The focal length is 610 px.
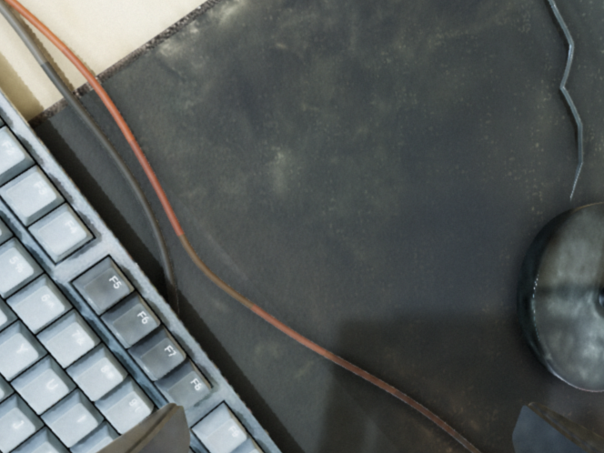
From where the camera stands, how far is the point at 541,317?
0.369 metres

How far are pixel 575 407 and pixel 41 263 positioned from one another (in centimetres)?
34.4

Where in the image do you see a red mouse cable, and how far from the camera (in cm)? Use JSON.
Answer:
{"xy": [99, 89], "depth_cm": 28.3}

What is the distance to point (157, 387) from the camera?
28.5cm

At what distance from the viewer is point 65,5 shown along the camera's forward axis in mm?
284

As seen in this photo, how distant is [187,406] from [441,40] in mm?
246

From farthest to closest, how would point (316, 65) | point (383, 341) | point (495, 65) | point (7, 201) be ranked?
point (495, 65), point (383, 341), point (316, 65), point (7, 201)

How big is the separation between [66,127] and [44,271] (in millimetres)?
66

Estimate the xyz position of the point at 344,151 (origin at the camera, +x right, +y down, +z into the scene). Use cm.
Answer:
(2.3, -4.1, 33.6)

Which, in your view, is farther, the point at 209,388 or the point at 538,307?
the point at 538,307

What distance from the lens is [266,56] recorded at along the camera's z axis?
31.6 centimetres

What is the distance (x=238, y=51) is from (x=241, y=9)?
0.070ft

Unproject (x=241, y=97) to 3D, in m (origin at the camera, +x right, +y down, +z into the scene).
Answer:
(-0.031, -0.065, 0.312)

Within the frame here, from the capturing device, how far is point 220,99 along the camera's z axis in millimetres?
308

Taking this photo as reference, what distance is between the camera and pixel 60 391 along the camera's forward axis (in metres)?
0.256

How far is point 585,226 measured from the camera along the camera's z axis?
0.380 metres

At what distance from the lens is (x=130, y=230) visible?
11.57 inches

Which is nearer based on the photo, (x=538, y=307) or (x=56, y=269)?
(x=56, y=269)
